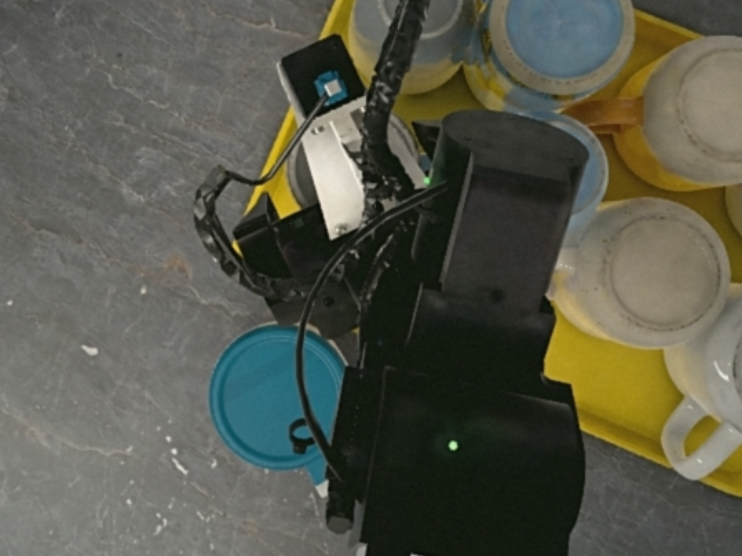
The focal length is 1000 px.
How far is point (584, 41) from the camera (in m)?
0.558
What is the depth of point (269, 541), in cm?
66.5
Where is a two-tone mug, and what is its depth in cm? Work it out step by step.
Pixel: (715, 92)
Edge pixels: (659, 59), (728, 185)
Span in the image = √((728 − 659)² + (185 − 59)²) = 144 px
Actual span ≈ 8.4 cm
Depth = focal length × actual span / span in the image = 1000 × 8.4 / 144 = 58.3 cm
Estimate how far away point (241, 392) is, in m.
0.595
